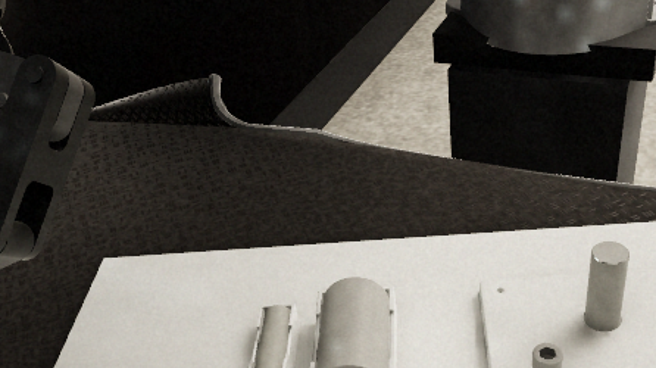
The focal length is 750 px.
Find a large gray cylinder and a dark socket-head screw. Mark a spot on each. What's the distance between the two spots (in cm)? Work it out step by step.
Large gray cylinder: at (343, 336), depth: about 33.9 cm
Dark socket-head screw: at (543, 359), depth: about 32.0 cm
Difference in the image plane: about 8.5 cm
Depth difference = 33.9 - 32.0 = 1.9 cm
Straight-line distance = sqrt(difference in the image plane^2 + depth difference^2) = sqrt(8.5^2 + 1.9^2) = 8.7 cm
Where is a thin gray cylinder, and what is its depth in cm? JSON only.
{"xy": [271, 356], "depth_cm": 36.1}
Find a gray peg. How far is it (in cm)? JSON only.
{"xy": [614, 274], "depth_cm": 33.1}
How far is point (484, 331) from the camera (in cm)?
37.2
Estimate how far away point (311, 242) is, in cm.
46.1
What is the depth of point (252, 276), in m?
0.432
